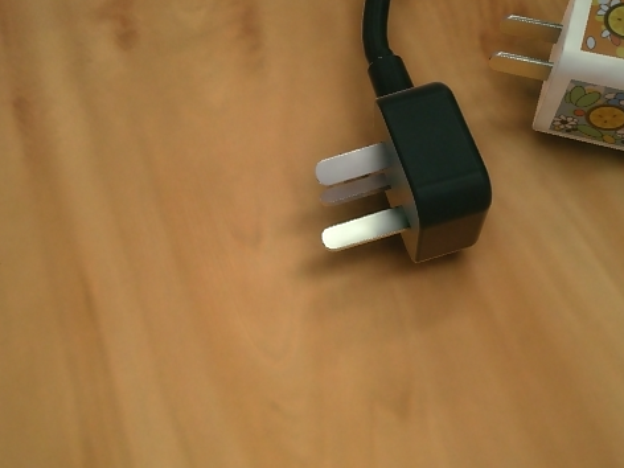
Operator: Less than 4 in between the lens and the black plug at pixel column 429, row 126? Return a boolean.
Robot: False
Operator: Say the depth of the point at column 299, row 128. I need it in inches. Just the number.
Robot: 7.4
Operator: From the black plug at pixel column 429, row 126, how far is the point at column 206, row 427? I need it in inches. Just the number.
Robot: 3.5
Operator: Determine whether the point at column 542, row 183 or the point at column 41, row 0 is closer to the camera.
Robot: point at column 542, row 183
Operator: From this vantage point, how far off is the point at column 583, row 394? I need it in inches. Just the number.
Robot: 6.0
Operator: What's the depth to the point at column 48, row 345? I need it in inches. Just the number.
Robot: 6.7
